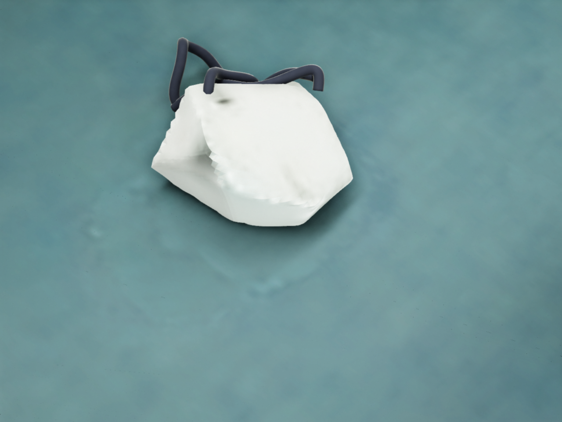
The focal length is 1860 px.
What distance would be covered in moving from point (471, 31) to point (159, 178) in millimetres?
106

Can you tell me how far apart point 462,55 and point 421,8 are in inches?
0.83

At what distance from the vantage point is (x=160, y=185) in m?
0.513

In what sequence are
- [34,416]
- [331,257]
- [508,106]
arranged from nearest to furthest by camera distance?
[34,416], [331,257], [508,106]

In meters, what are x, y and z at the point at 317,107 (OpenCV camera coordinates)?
(0.010, -0.028, 0.503)

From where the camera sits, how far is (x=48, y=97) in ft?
1.739

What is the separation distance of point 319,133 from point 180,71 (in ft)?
0.147

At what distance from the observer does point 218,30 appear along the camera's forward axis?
21.52 inches

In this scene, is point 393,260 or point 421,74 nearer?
point 393,260

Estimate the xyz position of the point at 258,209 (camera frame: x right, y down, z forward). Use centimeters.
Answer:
(-0.6, 0.0, 49.5)

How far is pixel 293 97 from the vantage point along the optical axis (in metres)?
0.503

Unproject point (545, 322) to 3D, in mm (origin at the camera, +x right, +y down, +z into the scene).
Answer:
(70, 30, 491)

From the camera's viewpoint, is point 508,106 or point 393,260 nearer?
point 393,260

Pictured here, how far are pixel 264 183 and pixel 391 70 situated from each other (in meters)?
0.073

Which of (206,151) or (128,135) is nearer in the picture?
(206,151)

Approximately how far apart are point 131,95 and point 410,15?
3.45 inches

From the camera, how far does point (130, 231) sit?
0.504 meters

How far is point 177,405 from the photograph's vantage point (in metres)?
0.473

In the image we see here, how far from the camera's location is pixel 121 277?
1.625 feet

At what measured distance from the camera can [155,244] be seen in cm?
50.2

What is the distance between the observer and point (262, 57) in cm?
54.1

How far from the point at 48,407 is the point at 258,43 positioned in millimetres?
133

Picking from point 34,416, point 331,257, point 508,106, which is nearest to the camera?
point 34,416
